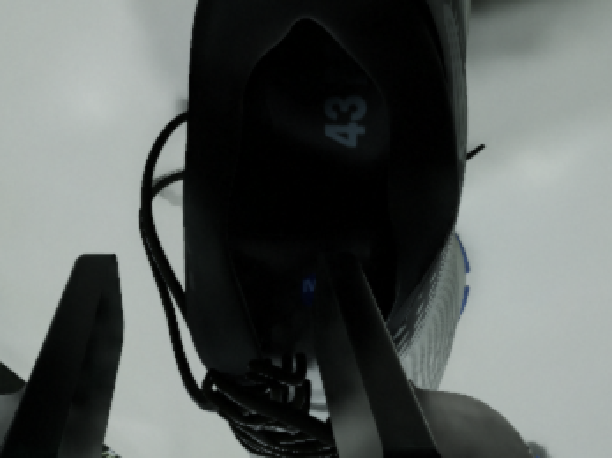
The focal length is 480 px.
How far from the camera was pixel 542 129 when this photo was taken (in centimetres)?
20.1

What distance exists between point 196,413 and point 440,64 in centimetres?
29.1

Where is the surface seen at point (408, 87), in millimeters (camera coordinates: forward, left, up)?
(103, -21, 31)

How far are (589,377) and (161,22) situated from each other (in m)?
0.26

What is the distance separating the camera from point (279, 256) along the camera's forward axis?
14.9 cm

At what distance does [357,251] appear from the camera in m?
0.16

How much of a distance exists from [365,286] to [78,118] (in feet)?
0.60

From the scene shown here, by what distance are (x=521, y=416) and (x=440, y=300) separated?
0.15 metres

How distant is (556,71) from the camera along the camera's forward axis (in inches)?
7.37

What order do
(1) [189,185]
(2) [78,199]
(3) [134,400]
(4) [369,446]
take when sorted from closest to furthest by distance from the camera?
(4) [369,446] < (1) [189,185] < (2) [78,199] < (3) [134,400]

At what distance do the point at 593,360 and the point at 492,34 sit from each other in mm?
163

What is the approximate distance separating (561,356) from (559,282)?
0.04 m

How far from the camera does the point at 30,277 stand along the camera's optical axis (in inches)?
10.88

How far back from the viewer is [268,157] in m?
0.18

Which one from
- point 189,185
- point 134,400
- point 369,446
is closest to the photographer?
point 369,446

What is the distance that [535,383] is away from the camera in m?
0.28

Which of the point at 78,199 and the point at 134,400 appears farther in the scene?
the point at 134,400

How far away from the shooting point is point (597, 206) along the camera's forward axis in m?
0.22

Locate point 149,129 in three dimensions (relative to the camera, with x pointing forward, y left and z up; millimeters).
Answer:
(212, 75, 47)

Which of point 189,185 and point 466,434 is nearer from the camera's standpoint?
point 466,434

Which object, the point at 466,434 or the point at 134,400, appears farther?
the point at 134,400

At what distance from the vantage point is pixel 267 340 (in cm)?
16.9

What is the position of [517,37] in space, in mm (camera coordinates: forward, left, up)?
(180, -75, 71)
